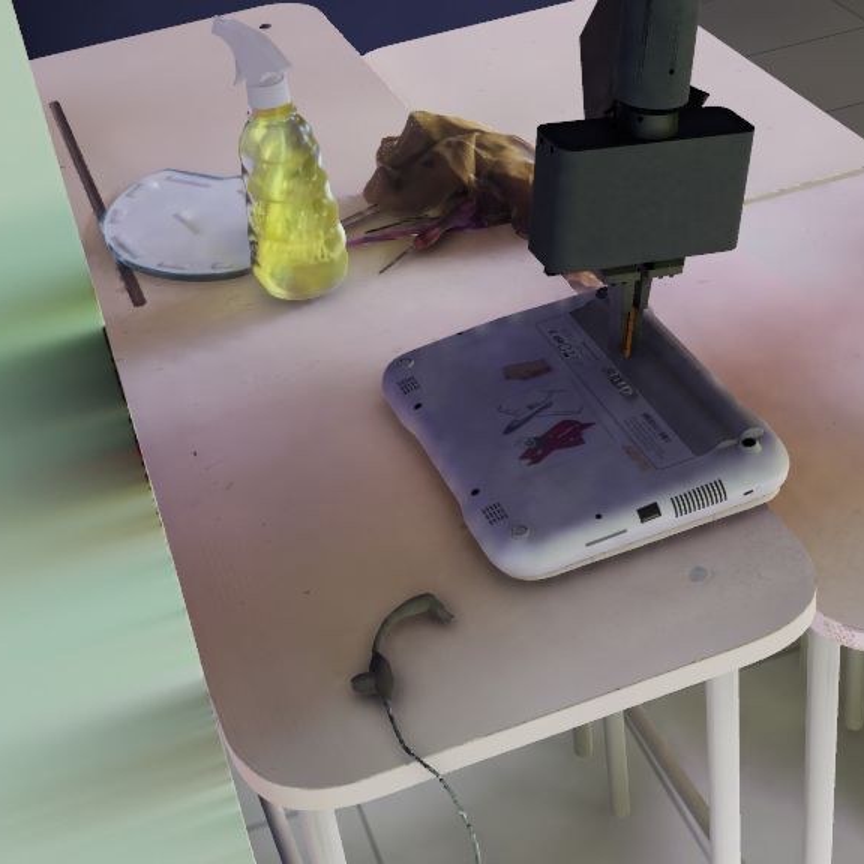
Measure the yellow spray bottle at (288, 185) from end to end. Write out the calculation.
True size: about 15.8 cm
Edge pixels: (278, 106), (304, 299)
Apparent size = sqrt((304 - 278)^2 + (299 - 106)^2) = 195 px
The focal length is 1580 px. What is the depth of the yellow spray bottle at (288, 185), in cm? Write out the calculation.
Distance from the camera = focal length * true size / apparent size = 1580 * 15.8 / 195 = 128.0 cm
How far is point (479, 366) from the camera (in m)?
1.132
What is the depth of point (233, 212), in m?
1.426
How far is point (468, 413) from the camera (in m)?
1.090
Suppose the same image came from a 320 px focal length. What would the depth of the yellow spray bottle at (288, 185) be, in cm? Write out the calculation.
Distance from the camera = focal length * true size / apparent size = 320 * 15.8 / 195 = 25.9 cm
